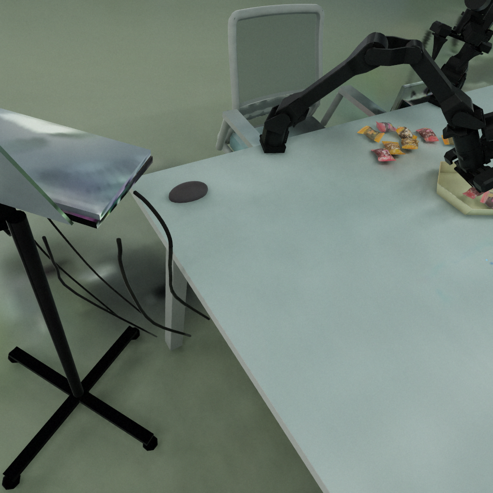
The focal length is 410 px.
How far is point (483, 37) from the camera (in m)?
1.169
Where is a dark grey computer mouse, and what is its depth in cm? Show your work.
Position in the image: (194, 188)
Edge pixels: (168, 195), (207, 187)
Size in pixels = √((207 - 168)² + (195 - 187)²) = 40 px
True size ≈ 10.0 cm
Depth = focal length × true size / size in pixels = 410 × 10.0 / 40 = 102.5 cm
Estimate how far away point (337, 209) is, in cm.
107.5
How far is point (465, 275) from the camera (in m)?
0.992
